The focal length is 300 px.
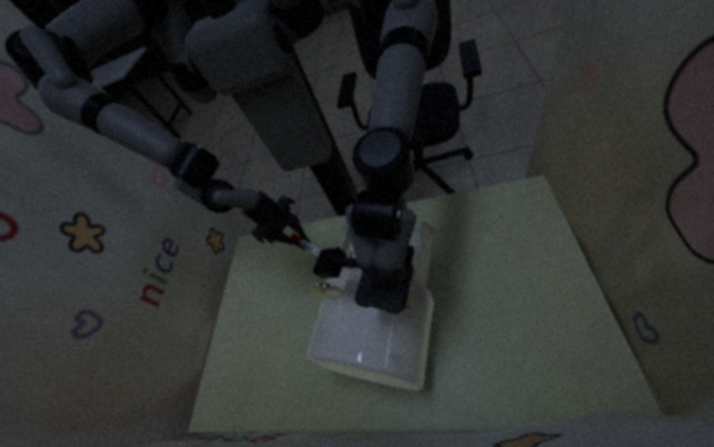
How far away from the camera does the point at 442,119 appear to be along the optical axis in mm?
1508

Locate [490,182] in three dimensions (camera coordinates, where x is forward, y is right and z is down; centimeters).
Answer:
(178.7, 79.2, -23.5)

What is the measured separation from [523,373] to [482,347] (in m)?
0.087

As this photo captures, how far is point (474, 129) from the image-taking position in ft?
6.840

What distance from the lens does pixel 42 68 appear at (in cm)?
45.3

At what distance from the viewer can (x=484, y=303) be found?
2.243ft

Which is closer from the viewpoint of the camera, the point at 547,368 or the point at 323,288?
the point at 323,288

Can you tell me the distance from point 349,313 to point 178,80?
2.205 ft

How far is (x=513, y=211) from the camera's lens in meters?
0.800

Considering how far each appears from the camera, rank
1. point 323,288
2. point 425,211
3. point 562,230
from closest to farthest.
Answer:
point 323,288
point 562,230
point 425,211

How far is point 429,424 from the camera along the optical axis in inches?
22.65

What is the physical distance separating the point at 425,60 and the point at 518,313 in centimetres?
55.3

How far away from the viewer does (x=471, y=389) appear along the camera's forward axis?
590 millimetres

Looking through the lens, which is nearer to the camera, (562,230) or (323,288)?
(323,288)

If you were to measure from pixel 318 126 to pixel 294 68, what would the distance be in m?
0.154

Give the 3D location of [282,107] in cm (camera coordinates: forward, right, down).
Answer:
(76.7, -18.9, -29.0)

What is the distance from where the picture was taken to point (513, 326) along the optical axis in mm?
638

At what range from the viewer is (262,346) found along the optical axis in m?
0.786

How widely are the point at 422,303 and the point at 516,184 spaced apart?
20.14 inches

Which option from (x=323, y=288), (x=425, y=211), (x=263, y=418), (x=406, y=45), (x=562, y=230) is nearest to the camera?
(x=406, y=45)

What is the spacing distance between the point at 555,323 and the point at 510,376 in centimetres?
15.0

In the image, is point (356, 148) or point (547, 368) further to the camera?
point (547, 368)

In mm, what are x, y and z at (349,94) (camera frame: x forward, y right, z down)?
(1492, -40, -625)
